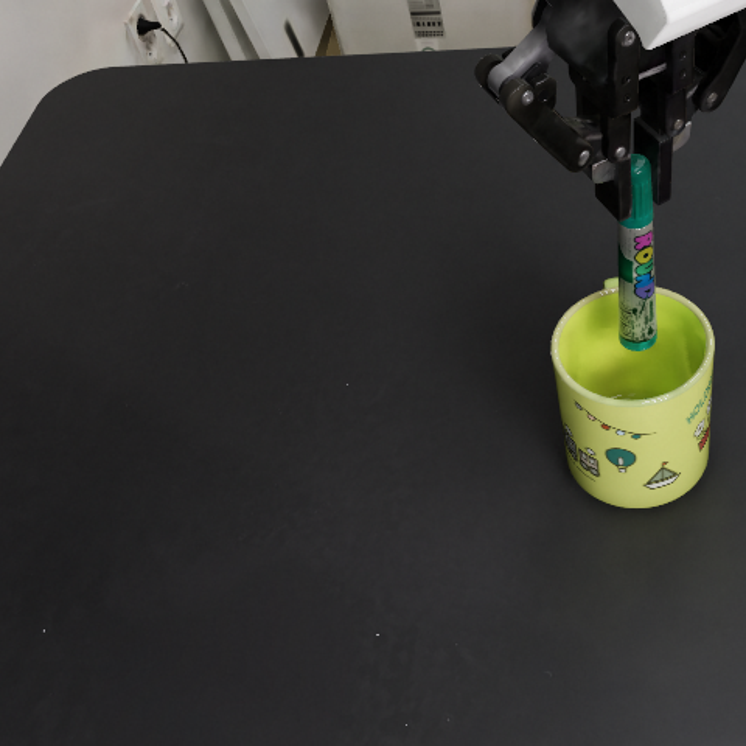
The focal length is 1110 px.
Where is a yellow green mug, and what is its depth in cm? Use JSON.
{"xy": [644, 459], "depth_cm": 59.0}
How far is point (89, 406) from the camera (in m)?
0.723
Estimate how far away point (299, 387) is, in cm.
71.5
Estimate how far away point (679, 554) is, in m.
0.606
